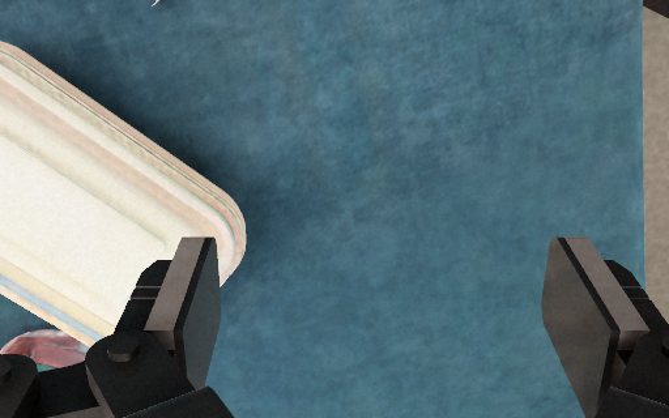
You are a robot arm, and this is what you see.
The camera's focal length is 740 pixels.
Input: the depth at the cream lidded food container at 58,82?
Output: Around 37.6 centimeters.
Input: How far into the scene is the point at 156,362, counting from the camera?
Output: Its depth is about 11.6 centimeters.
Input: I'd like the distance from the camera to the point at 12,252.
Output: It's 41.0 centimeters away.
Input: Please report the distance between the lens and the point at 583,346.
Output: The camera is 13.9 centimeters from the point at 583,346.
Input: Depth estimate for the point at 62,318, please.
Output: About 42.7 centimeters.
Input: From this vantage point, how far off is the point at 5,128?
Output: It's 37.9 centimeters away.
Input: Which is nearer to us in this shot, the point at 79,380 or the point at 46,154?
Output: The point at 79,380 is closer.
